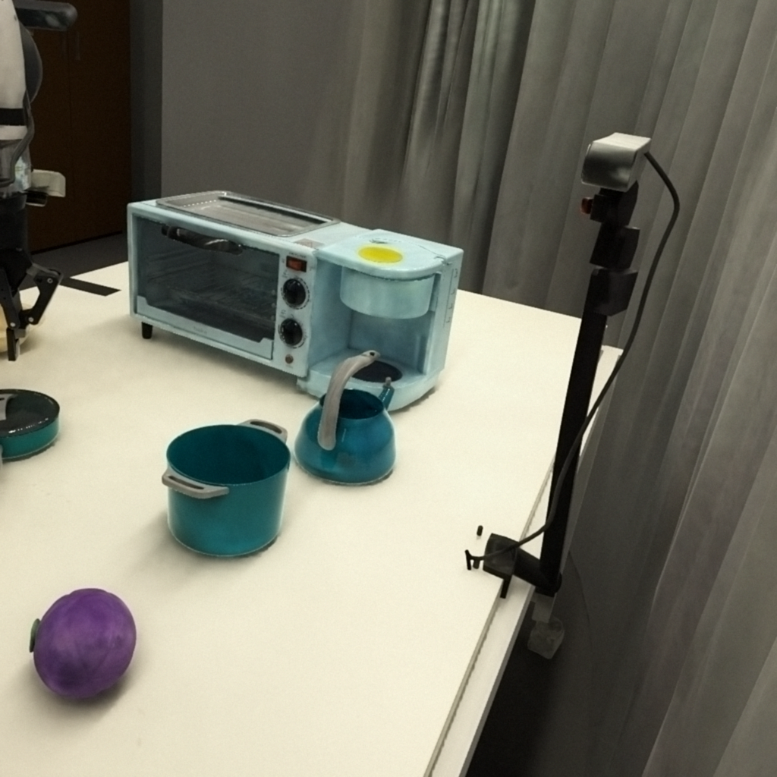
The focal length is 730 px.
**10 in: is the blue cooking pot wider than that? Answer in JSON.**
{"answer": false}

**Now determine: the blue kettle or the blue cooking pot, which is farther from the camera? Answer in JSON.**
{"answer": "blue kettle"}

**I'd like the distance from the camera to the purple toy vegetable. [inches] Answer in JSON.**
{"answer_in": 18.9}

